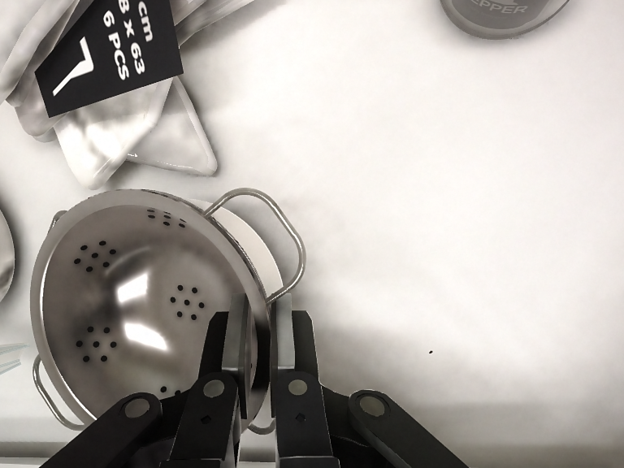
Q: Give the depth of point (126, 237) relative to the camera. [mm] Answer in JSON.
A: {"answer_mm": 155}
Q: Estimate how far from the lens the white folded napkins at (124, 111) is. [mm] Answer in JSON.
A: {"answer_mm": 163}
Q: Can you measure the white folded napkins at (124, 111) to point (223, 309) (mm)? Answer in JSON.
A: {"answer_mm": 95}
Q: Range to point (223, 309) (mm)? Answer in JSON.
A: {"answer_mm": 161}
